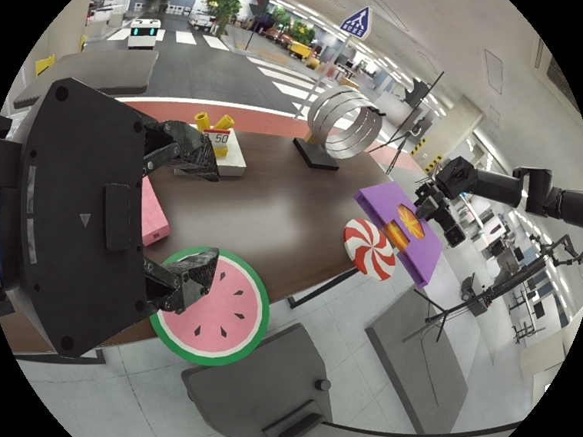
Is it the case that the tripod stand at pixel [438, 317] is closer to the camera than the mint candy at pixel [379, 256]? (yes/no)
No
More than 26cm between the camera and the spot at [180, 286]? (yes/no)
No
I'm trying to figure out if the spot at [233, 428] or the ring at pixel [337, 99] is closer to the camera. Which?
The ring at pixel [337, 99]
